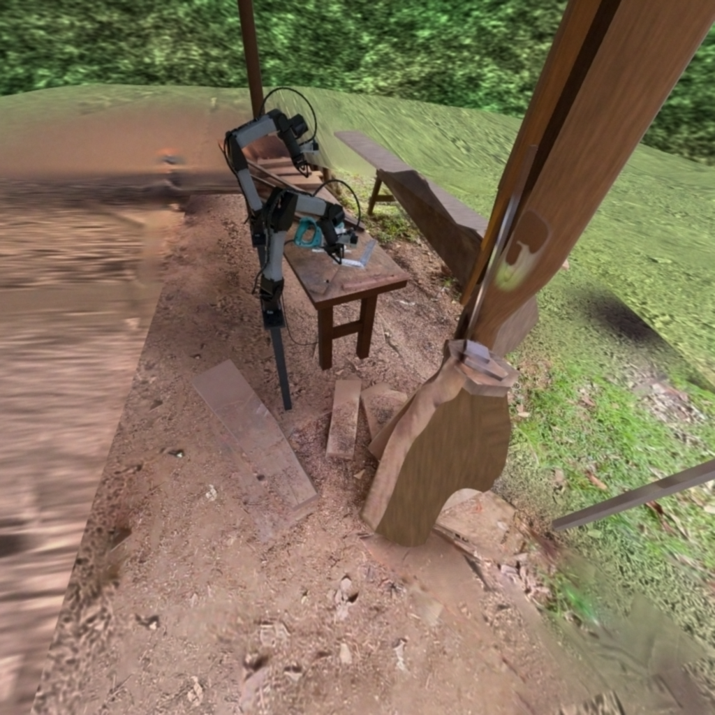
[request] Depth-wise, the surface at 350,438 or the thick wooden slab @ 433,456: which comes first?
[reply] thick wooden slab @ 433,456
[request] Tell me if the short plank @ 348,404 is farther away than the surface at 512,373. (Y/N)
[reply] Y
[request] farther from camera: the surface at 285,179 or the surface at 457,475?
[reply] surface at 285,179
